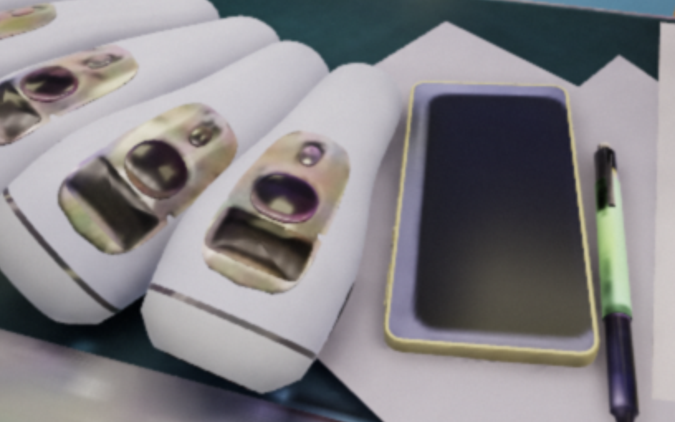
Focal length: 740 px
Prompt: Find the distance between the pen seen at (616,353) and the camera.
Response: Somewhere near 27.0 cm.

Prompt: camera to the point at (189,73) distance pls
Response: Roughly 36.2 cm from the viewpoint.

Prompt: Which of these two is further from the camera: the black phone seen at (521,268), the point at (411,113)?
Response: That would be the point at (411,113).

